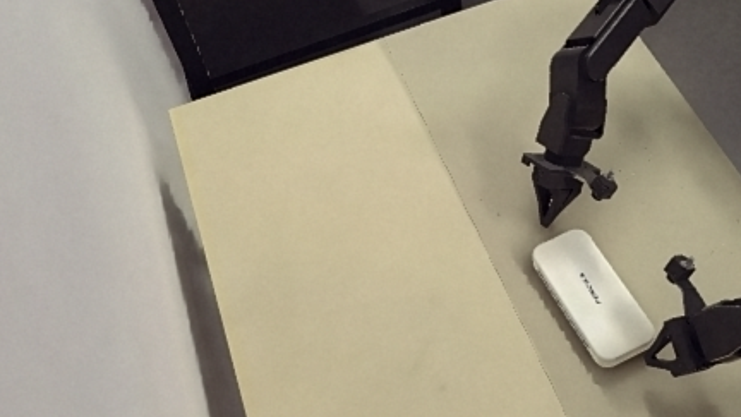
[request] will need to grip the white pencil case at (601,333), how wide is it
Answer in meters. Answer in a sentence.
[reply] The white pencil case at (601,333) has a width of 0.09 m.
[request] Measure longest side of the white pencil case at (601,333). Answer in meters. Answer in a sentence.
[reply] Based on the photo, the length of the white pencil case at (601,333) is estimated at 0.20 m.
